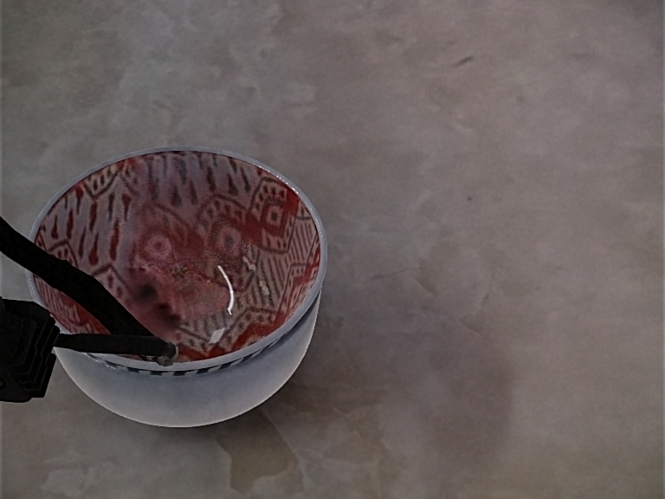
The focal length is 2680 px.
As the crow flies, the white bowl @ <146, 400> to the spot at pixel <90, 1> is 29.8cm.
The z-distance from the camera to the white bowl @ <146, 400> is 106.6cm.
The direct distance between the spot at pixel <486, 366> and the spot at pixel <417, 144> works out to 13.6cm.
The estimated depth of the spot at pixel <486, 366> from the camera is 114.0cm.
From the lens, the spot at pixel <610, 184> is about 121.2cm away.
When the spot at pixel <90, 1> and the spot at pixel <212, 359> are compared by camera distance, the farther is the spot at pixel <90, 1>.
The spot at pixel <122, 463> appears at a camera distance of 110.5cm.
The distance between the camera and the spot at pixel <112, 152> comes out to 122.9cm.
